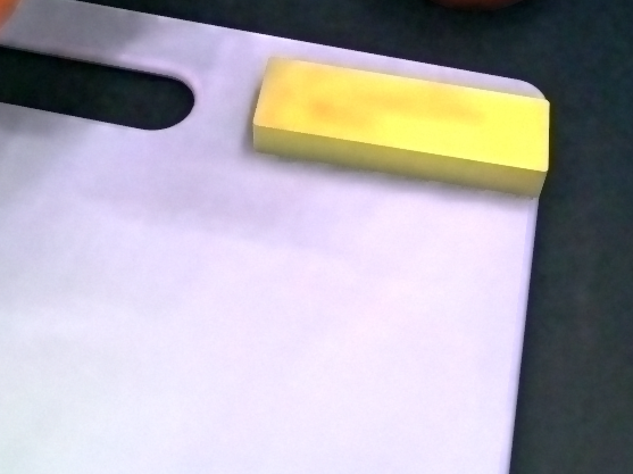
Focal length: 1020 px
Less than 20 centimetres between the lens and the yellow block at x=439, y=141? No.
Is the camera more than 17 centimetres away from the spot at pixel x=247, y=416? Yes.
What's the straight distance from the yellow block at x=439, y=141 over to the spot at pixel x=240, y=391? distance from the yellow block at x=439, y=141 to the spot at pixel x=240, y=391 is roughly 8.1 centimetres
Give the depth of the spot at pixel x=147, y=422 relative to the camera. The camera is separated from the spot at pixel x=147, y=422 by 22.7 centimetres.
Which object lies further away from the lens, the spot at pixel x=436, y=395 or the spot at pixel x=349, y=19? Depth comparison of the spot at pixel x=436, y=395 and the spot at pixel x=349, y=19: the farther is the spot at pixel x=349, y=19.
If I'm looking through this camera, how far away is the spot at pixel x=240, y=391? The spot at pixel x=240, y=391 sits 23.2 centimetres from the camera.
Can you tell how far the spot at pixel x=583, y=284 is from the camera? Relative to the camera, the spot at pixel x=583, y=284 sits at a depth of 25.6 centimetres.
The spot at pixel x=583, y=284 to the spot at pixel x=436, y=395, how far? The distance from the spot at pixel x=583, y=284 to the spot at pixel x=436, y=395 is 5.3 centimetres.
